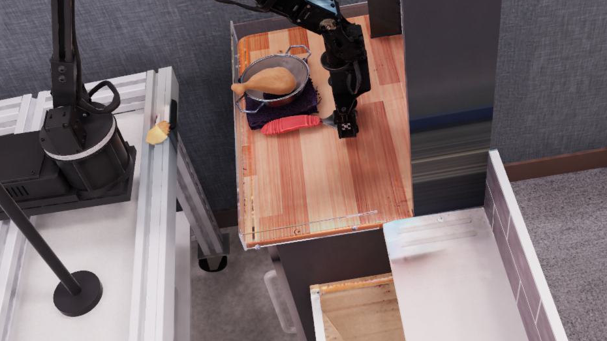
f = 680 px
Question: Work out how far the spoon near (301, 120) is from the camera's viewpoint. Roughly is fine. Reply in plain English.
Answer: Measured from the camera, the spoon near (301, 120) is 35 inches away.

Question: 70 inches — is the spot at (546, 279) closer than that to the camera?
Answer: Yes.

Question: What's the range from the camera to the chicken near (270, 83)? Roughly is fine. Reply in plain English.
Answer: From where the picture was taken, the chicken near (270, 83) is about 36 inches away.

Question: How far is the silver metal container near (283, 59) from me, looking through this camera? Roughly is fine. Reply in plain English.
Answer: The silver metal container near (283, 59) is at a depth of 38 inches.

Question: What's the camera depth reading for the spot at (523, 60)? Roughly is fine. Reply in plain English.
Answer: In camera coordinates, the spot at (523, 60) has a depth of 49 inches.

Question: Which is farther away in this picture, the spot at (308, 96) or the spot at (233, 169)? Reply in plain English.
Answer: Comparing the spot at (308, 96) with the spot at (233, 169), the object at greater depth is the spot at (233, 169).

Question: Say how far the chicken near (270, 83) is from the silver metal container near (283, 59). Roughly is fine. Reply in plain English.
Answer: From the chicken near (270, 83) to the silver metal container near (283, 59) it is 2 inches.

